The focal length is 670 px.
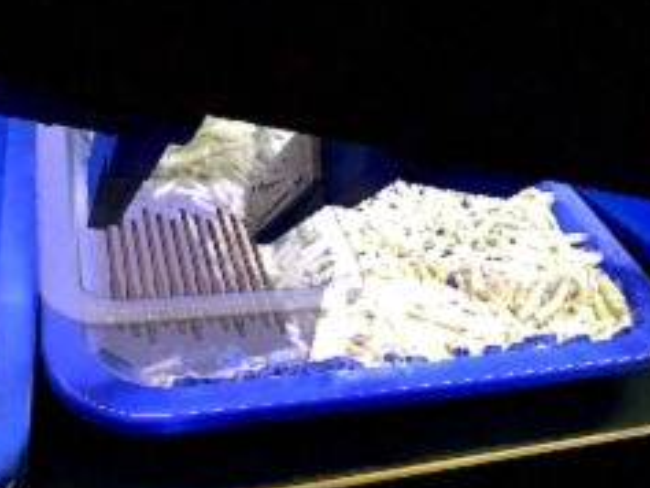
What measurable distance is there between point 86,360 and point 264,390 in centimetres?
6.8

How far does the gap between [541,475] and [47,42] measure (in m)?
1.332

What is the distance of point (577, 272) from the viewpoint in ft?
1.256

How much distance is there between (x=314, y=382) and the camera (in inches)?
10.70

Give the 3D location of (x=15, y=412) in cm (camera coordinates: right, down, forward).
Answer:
(-10.5, 5.8, 23.1)

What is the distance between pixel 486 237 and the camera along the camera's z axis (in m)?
0.402

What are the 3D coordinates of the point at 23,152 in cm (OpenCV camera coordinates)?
(-14.8, -4.4, 34.6)

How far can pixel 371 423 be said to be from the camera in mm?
308

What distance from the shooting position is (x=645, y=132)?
3.99 inches

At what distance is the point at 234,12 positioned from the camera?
2.76 inches

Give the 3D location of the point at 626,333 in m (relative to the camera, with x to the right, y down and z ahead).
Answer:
(0.156, 0.046, 0.336)

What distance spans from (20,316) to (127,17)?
8.83 inches

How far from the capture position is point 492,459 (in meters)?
0.305

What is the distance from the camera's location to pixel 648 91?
0.295ft

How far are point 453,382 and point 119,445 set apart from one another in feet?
0.468

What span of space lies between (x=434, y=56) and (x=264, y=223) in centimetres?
9.3

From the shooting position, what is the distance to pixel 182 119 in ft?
0.317
